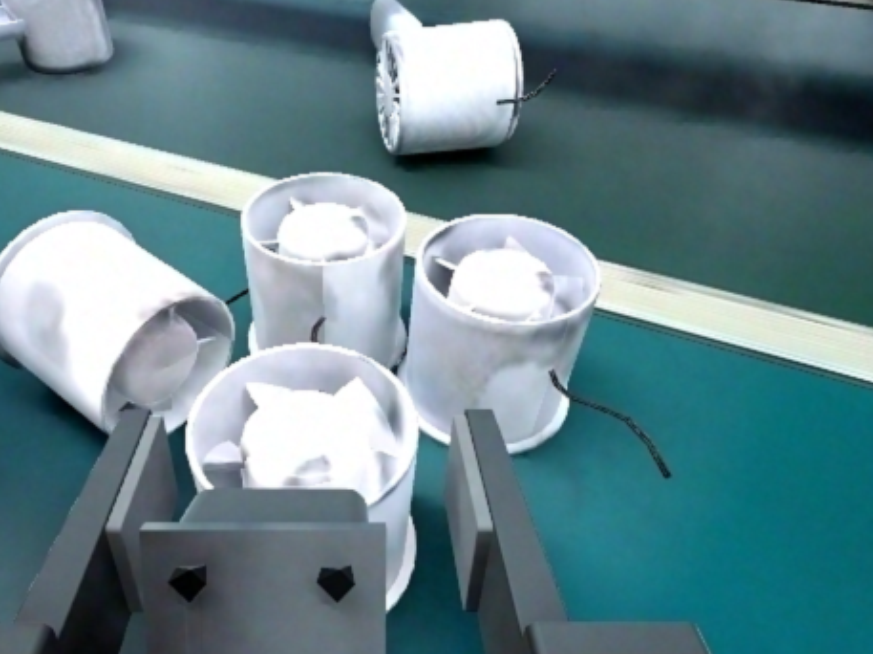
**Question:** Follow the gripper's pointing line: does it get within 0.03 m of the white fan insert at [123, 339]? (Y/N)
**Answer:** N.

**Question:** Follow the gripper's pointing line: does it get within 0.03 m of the white fan housing at [455, 87]? (Y/N)
**Answer:** N.

**Question:** Is the white fan at [52, 35] positioned less than 0.7 m from the arm's fingertips? (Y/N)
**Answer:** Y.

**Question:** If the hand keeps moving straight where it points, how far until the fingertips are level with the white fan insert at [123, 339]? Round it.
**Answer:** 0.02 m.

**Question:** Where does the spot at pixel [56, 39] sit laterally compared with the fingertips? Round it.
**Answer:** Left by 0.16 m.

**Question:** Which direction and how far sideways to align the fingertips with the spot at pixel [728, 318]? Round it.
**Answer:** Right by 0.15 m.

